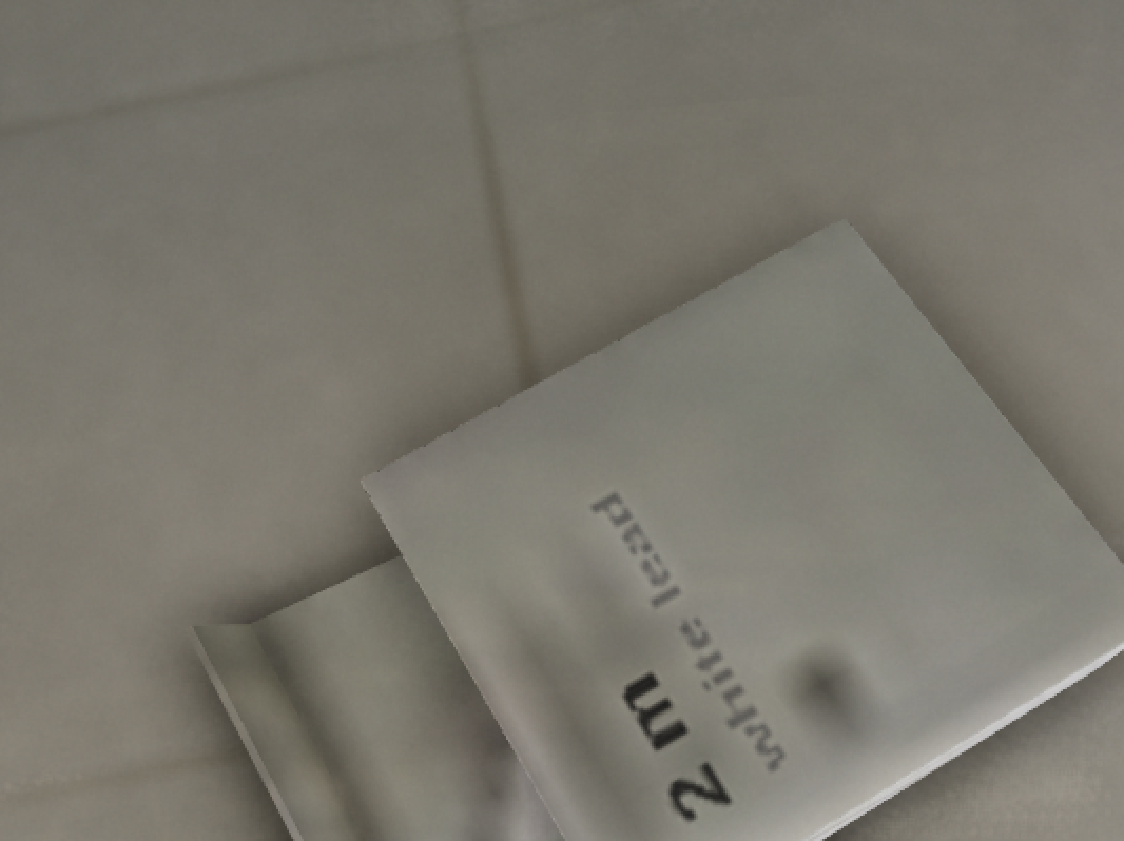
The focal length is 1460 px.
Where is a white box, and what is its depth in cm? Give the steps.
Location: (747, 616)
Opposite edges: (287, 825), (1013, 430)
Apparent size = √((1013 − 287)² + (825 − 430)²) = 826 px
Actual size ≈ 10.6 cm
Distance from the camera = focal length × actual size ÷ apparent size = 1460 × 10.6 ÷ 826 = 18.7 cm
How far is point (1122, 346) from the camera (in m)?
0.224
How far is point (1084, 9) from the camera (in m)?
0.246
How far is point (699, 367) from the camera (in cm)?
19.0
